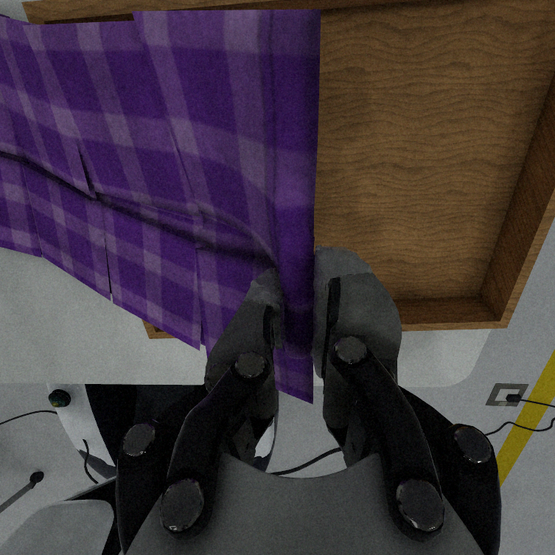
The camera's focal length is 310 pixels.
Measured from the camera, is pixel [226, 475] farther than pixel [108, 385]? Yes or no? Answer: no
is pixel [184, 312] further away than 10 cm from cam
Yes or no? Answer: yes
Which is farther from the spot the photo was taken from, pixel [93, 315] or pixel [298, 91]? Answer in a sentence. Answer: Looking at pixel [93, 315] and pixel [298, 91], the one further back is pixel [93, 315].
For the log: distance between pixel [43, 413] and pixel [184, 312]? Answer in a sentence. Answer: The estimated distance from pixel [184, 312] to pixel [43, 413] is 164.6 cm.
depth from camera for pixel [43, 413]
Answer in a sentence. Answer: The camera is separated from pixel [43, 413] by 139.1 cm.
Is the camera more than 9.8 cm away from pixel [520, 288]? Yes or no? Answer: yes
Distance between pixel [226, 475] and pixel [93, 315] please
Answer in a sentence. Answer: A straight line from pixel [226, 475] to pixel [93, 315] would be 30.4 cm long.
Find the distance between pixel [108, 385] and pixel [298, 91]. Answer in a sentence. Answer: A string stretched from pixel [108, 385] to pixel [298, 91] would measure 93.4 cm.
